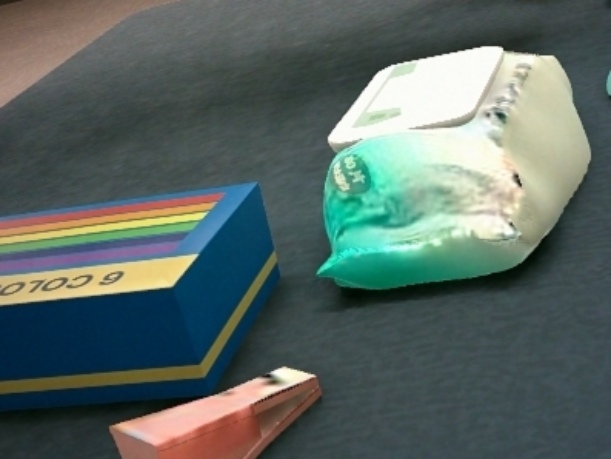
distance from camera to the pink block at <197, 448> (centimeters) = 37.9
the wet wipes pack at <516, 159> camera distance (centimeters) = 49.2
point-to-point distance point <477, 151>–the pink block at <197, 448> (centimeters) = 18.8
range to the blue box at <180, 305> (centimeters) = 43.7
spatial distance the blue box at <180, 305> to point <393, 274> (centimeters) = 9.8
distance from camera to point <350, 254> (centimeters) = 48.1
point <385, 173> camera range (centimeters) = 48.6
